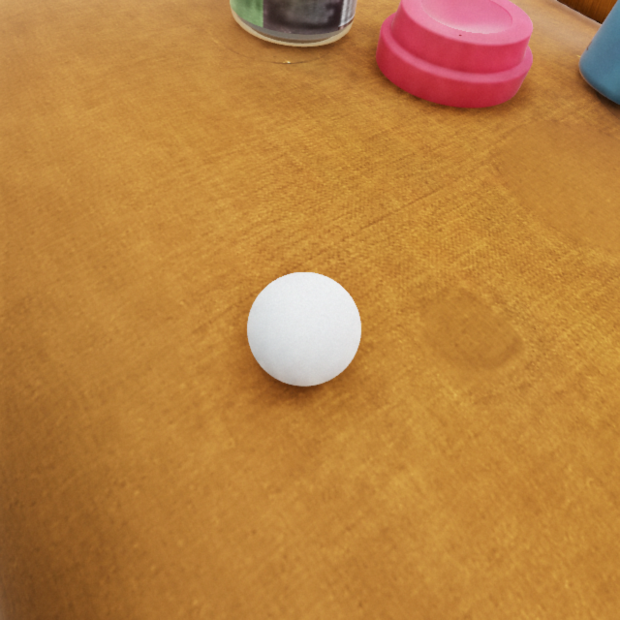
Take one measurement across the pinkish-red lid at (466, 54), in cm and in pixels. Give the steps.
Physical span ≈ 9.5 cm
Endpoints: (375, 54), (532, 54)
Span in pixels = 532 - 375 = 157 px
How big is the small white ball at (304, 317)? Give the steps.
Physical span ≈ 3.5 cm
Endpoints: (304, 272), (304, 386)
Span in pixels = 386 - 272 = 114 px
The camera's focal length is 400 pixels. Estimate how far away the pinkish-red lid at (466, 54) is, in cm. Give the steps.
Depth = focal length · physical span / span in pixels = 400 · 9.5 / 157 = 24.2 cm
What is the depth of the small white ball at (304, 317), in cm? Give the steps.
Depth = focal length · physical span / span in pixels = 400 · 3.5 / 114 = 12.3 cm
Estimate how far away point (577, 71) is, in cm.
27.8
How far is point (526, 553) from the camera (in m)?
0.12
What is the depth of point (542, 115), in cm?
24.2
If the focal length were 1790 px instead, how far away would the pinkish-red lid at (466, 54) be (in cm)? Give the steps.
Depth = focal length · physical span / span in pixels = 1790 · 9.5 / 157 = 108.3 cm
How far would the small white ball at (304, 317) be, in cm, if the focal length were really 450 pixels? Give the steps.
Depth = focal length · physical span / span in pixels = 450 · 3.5 / 114 = 13.8 cm
